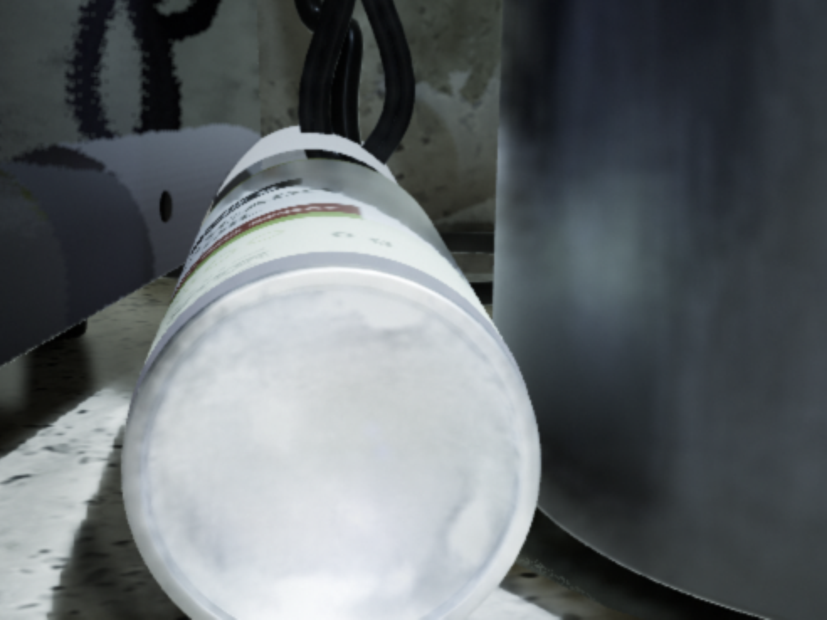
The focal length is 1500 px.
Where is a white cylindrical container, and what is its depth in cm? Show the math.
Position in the image: (357, 427)
Opposite edges: (141, 373), (520, 373)
Apparent size = 520 - 141 = 379 px
True size: about 4.7 cm
Depth = focal length * true size / apparent size = 1500 * 4.7 / 379 = 18.6 cm
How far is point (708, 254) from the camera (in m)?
0.182
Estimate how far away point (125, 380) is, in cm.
34.2
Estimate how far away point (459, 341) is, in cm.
18.7
